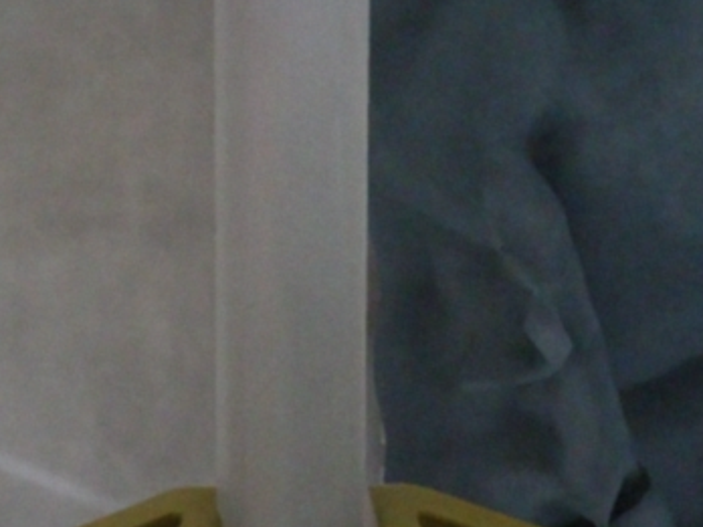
Query: Work out whether the point at [87, 89] or the point at [501, 289] is the more distant one.
Result: the point at [87, 89]
Query: How far does the camera sit from the point at [518, 3]?
Result: 15.7 cm
Query: Who is nearer to the camera, the point at [685, 265] or the point at [504, 116]?
Result: the point at [504, 116]
Query: Distance of the point at [350, 150] from the lens?
Result: 7.6 cm
Query: how far is the point at [518, 3] from the point at [350, 150] in real life
Result: 9.3 cm
Query: So how far away from us is the point at [475, 501] in this picture?
Result: 16.1 cm
Query: how far is the point at [475, 501] from the point at [504, 116] in real life
Result: 6.6 cm
